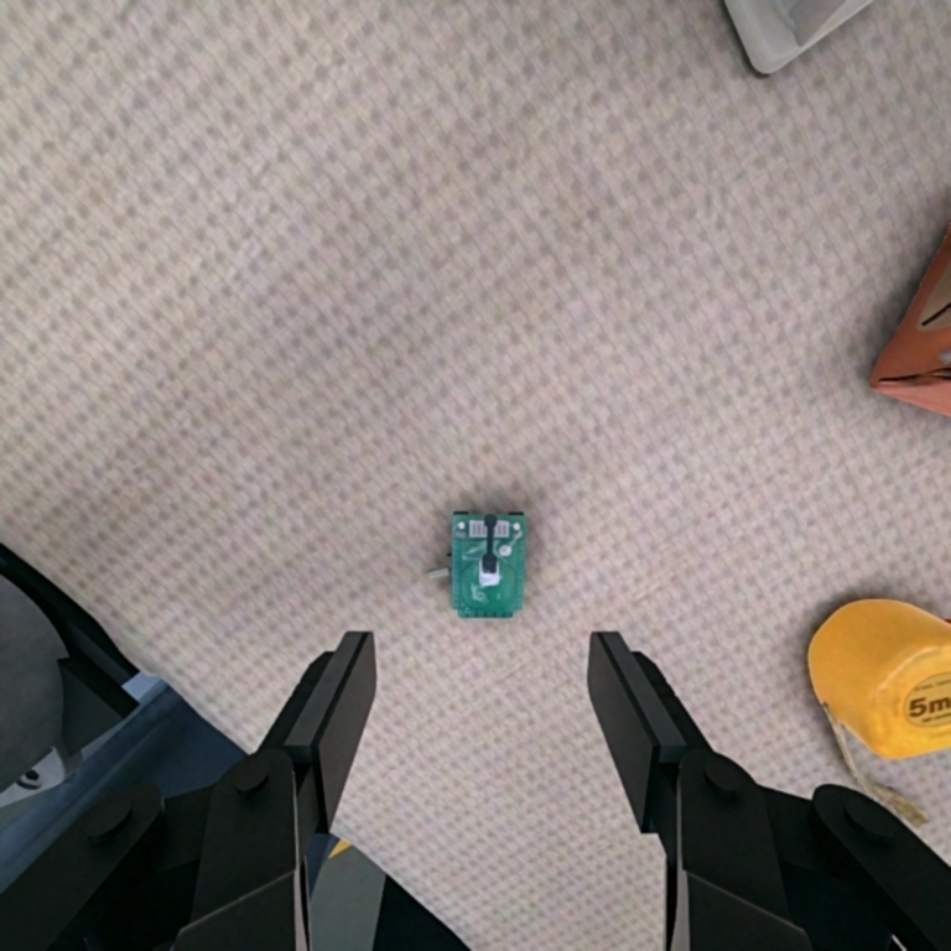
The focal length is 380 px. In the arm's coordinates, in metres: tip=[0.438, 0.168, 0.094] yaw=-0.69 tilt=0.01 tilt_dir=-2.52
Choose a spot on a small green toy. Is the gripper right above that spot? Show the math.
Small green toy: at (487, 566)
Where the gripper would land: (479, 559)
Offset right in the picture ≈ 0.003 m
Offset up in the picture ≈ 0.001 m
Picture right, in the arm's axes = (cos(yaw), sin(yaw)) = (cos(-0.69), sin(-0.69)) = (0.771, -0.637)
Picture up, in the arm's axes = (-sin(yaw), cos(yaw)) = (0.637, 0.771)
Move = offset right × picture right + offset up × picture up = 0.003 × (0.771, -0.637) + 0.001 × (0.637, 0.771) = (0.003, -0.001) m
Target = tip + move = (0.438, 0.168) + (0.003, -0.001) = (0.441, 0.167) m
Distance to move = √(0.003² + (-0.001)²) = 0.003 m
Lined up (within 0.02 m)? 0.003 < 0.02, so yes
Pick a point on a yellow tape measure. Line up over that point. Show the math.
Yellow tape measure: at (899, 689)
Where the gripper would land: (479, 559)
Offset right in the picture ≈ 0.189 m
Offset up in the picture ≈ -0.055 m
Picture right, in the arm's axes = (cos(yaw), sin(yaw)) = (cos(-0.69), sin(-0.69)) = (0.771, -0.637)
Picture up, in the arm's axes = (-sin(yaw), cos(yaw)) = (0.637, 0.771)
Move = offset right × picture right + offset up × picture up = 0.189 × (0.771, -0.637) + (-0.055) × (0.637, 0.771) = (0.111, -0.163) m
Target = tip + move = (0.438, 0.168) + (0.111, -0.163) = (0.549, 0.005) m
Distance to move = √(0.111² + (-0.163)²) = 0.197 m
Already lined up (within 0.02 m)? 0.197 ≥ 0.02, so no
